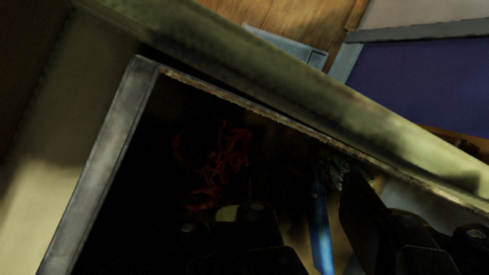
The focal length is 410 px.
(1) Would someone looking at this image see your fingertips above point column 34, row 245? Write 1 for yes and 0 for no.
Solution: 1.
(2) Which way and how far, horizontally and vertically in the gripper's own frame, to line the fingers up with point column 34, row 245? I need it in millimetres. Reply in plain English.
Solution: The sideways and vertical offset from the gripper's axis to point column 34, row 245 is 116 millimetres left and 27 millimetres down.
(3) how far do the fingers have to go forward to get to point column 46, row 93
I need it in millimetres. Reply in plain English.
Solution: The along-axis distance from the fingertips to point column 46, row 93 works out to 16 millimetres.
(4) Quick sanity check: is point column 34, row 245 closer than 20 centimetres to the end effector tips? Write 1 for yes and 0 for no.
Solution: 1
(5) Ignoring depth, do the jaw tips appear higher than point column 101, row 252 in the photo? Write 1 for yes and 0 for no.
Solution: 1.
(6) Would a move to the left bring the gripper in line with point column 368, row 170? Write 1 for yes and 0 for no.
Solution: 0
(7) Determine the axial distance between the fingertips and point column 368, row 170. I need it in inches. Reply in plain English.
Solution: Depth-wise, along the approach, point column 368, row 170 lies in front of the fingers by 1.7 inches.
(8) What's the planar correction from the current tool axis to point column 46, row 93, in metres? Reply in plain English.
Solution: In the gripper frame, pointing the fingers straight at point column 46, row 93 calls for a shift of 0.106 metres left and 0.038 metres up.
